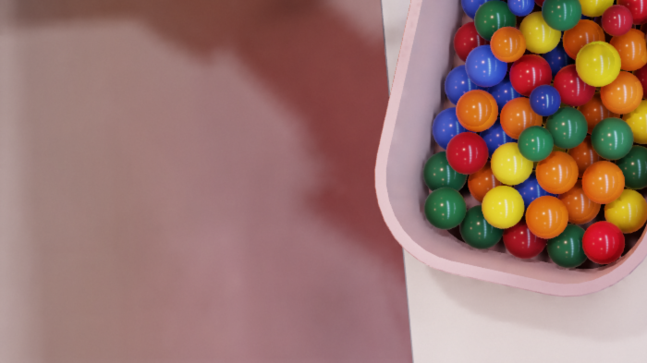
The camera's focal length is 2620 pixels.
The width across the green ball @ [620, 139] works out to 0.7 inches.
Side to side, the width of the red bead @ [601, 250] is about 0.7 inches.
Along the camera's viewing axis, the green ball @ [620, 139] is 41.4 inches out.
